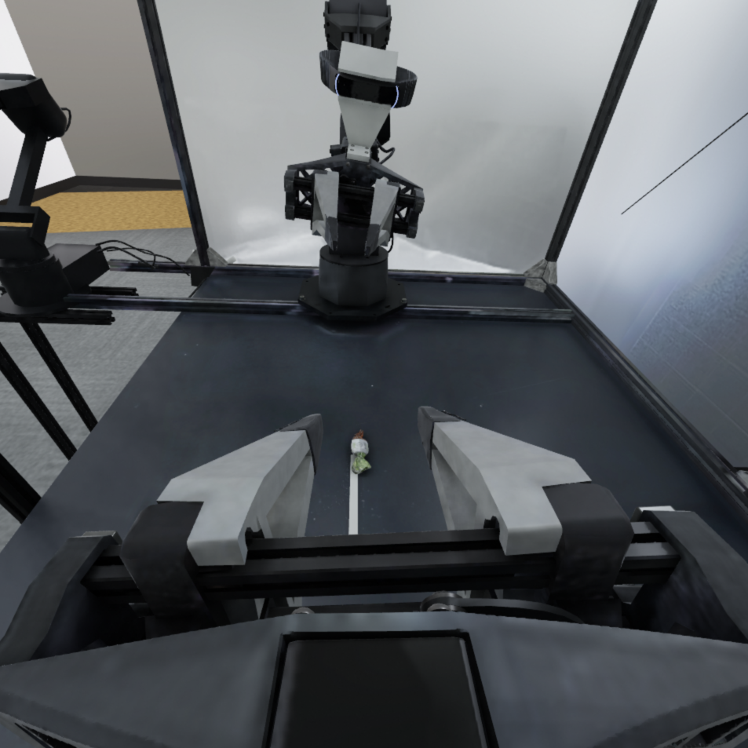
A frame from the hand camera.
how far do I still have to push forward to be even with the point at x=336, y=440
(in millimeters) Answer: Something like 228 millimeters.
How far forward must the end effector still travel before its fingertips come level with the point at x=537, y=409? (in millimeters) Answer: Approximately 299 millimeters.
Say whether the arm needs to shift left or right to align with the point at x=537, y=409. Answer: The answer is right.
